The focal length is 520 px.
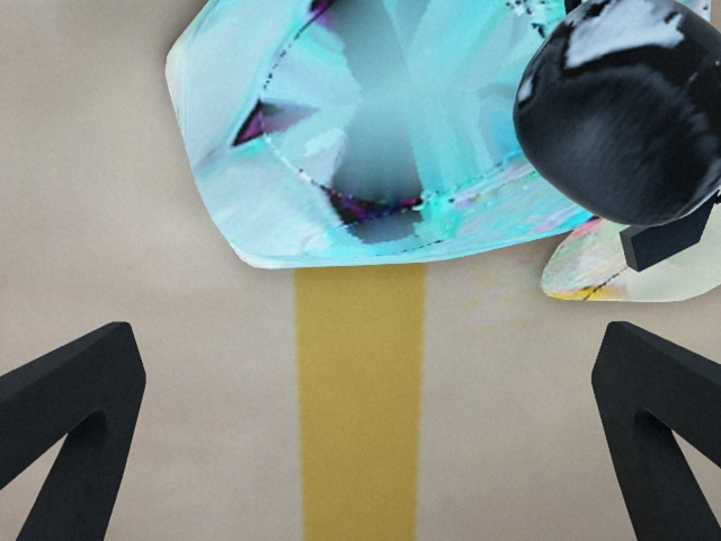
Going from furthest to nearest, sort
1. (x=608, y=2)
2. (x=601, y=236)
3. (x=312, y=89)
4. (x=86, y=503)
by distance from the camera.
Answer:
(x=601, y=236) > (x=312, y=89) > (x=608, y=2) > (x=86, y=503)

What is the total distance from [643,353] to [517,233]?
0.400ft

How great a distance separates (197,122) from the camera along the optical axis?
16.9 cm

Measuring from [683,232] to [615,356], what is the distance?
0.344ft

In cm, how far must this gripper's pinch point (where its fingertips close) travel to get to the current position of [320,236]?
9.2

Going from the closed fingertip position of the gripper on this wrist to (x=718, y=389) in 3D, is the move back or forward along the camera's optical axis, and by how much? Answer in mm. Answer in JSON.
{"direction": "back", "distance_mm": 30}

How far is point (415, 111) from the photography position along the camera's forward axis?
6.46 inches

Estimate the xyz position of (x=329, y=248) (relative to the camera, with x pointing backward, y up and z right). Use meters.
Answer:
(-0.182, 0.008, -0.011)

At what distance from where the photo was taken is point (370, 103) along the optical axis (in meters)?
0.163

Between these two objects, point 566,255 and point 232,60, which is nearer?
point 232,60

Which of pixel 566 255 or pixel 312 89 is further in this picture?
pixel 566 255

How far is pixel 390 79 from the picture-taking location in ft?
0.527

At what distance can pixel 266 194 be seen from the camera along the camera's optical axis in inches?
6.87

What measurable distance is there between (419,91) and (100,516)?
13.7 cm

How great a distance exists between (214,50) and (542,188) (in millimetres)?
115

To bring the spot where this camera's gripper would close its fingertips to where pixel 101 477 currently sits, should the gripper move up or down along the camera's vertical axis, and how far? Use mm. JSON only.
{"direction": "down", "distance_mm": 18}

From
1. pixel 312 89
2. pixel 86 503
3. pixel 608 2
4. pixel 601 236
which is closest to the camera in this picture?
pixel 86 503

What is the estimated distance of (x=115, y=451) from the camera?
0.084 metres

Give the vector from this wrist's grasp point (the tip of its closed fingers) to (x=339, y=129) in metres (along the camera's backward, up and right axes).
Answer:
(-0.073, 0.059, -0.008)

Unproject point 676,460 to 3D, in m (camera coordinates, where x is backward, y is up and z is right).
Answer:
(-0.078, -0.028, 0.047)

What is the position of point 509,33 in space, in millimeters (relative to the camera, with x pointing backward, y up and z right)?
(-156, 70, 44)

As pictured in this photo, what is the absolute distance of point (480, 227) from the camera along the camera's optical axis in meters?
0.180

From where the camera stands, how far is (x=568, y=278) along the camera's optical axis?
20.9 cm

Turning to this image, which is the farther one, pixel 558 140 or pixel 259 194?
pixel 259 194

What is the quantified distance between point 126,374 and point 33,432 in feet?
0.079

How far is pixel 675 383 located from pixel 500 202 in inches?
4.43

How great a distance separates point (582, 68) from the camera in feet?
0.453
